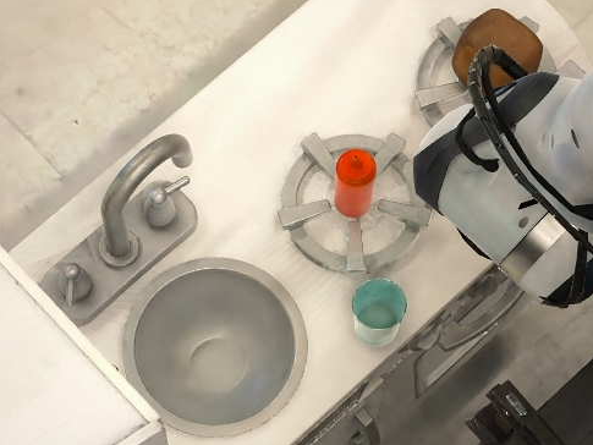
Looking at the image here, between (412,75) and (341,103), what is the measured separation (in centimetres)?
7.2

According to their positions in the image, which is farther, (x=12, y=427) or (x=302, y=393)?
(x=302, y=393)

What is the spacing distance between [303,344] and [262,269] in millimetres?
80

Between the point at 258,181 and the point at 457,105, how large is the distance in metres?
0.20

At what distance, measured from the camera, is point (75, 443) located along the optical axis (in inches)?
60.33

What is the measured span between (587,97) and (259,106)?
649 mm

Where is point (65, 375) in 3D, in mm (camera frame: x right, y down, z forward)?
(-163, 108, 1548)

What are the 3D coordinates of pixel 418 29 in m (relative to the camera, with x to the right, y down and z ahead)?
(0.114, -0.180, 2.051)

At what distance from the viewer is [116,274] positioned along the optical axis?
6.413 ft

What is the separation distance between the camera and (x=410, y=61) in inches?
80.32

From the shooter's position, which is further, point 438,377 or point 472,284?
point 438,377

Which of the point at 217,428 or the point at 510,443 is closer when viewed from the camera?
the point at 510,443

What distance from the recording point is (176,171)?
78.86 inches

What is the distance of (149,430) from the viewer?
1519 millimetres

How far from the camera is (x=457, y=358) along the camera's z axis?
2.29m

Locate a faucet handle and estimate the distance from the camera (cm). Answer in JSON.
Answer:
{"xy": [157, 208], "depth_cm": 193.8}

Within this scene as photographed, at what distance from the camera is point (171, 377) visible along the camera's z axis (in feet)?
6.54

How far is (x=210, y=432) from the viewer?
1.92 meters

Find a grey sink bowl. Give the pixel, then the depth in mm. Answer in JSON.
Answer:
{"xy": [240, 347], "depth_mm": 2012}

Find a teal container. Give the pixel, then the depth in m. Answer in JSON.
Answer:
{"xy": [375, 303], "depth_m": 1.956}
